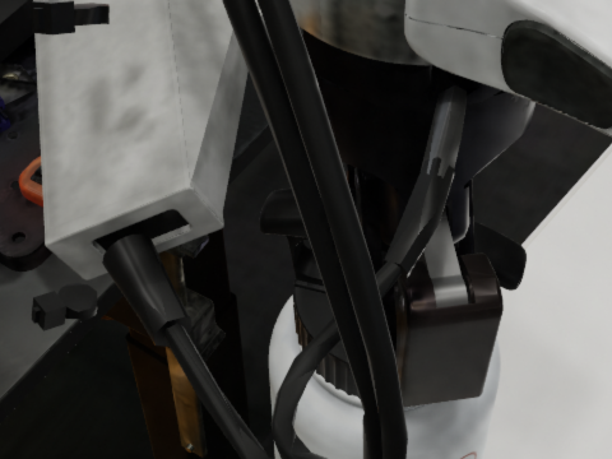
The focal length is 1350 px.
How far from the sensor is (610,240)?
2.706 feet

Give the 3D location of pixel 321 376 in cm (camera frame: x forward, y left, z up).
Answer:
(49.4, -0.6, -5.4)

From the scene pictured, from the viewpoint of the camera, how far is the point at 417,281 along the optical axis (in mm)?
377

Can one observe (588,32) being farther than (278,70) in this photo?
Yes

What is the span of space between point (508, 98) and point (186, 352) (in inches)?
4.73

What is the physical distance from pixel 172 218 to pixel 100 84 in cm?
4.2

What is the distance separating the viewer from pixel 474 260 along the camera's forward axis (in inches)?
15.14

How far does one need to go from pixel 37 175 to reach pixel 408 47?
43.0 cm

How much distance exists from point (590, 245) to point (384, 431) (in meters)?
0.616

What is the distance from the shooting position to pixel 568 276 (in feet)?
2.653

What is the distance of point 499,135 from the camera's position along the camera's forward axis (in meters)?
0.371

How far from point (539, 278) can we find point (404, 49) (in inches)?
19.83

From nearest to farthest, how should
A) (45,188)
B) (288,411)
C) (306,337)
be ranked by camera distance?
(288,411)
(45,188)
(306,337)

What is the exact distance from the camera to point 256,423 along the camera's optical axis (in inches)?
61.77

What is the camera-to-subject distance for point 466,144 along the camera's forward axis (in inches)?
14.43

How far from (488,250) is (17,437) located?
120.7 centimetres

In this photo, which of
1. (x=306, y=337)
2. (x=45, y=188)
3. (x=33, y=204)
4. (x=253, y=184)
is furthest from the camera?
(x=253, y=184)

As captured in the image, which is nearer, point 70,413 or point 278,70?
point 278,70

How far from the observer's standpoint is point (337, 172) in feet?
0.668

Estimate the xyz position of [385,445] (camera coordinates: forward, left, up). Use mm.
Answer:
(231, -14, -37)

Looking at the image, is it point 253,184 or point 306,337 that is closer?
point 306,337

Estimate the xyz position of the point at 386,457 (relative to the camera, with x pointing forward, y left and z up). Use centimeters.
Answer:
(23.3, -1.4, -3.9)

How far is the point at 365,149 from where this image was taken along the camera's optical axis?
1.213 ft
